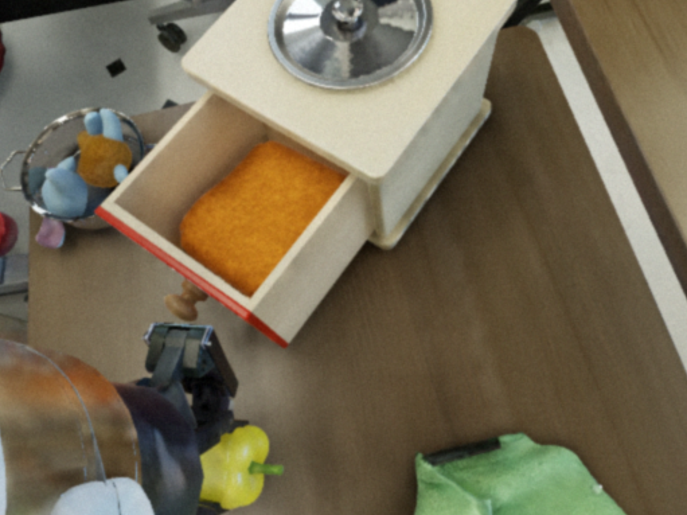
<question>Please tell me the depth of the plush elephant toy near (x=63, y=198) as seen from the camera.</question>
<answer>35.8 centimetres</answer>
<question>What is the true 3D distance from the plush elephant toy near (x=63, y=198) to the wooden chest near (x=354, y=137)?</question>
<answer>23.8 centimetres</answer>
<question>How far from the camera would you say point (x=686, y=464) is?</question>
<answer>28.2 centimetres</answer>
